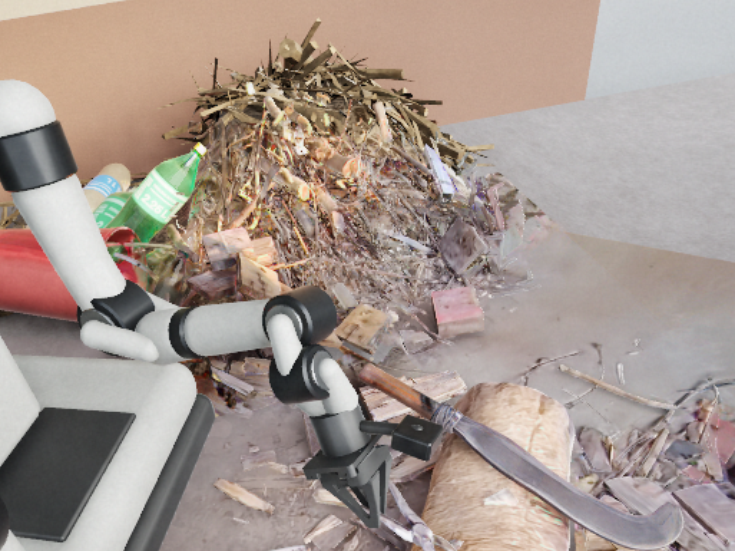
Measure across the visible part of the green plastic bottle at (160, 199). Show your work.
True size ≈ 10.2 cm
Endpoints: (141, 183), (175, 213)
Size in the image = √((175 - 141)² + (213 - 183)²) = 45 px
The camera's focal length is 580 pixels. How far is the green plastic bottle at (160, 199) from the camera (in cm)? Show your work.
Distance = focal length × true size / size in the image = 580 × 10.2 / 45 = 131.5 cm
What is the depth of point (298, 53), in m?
1.529
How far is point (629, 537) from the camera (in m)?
0.666
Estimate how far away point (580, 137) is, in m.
1.885
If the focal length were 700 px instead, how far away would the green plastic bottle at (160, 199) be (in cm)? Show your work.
Distance = focal length × true size / size in the image = 700 × 10.2 / 45 = 158.7 cm
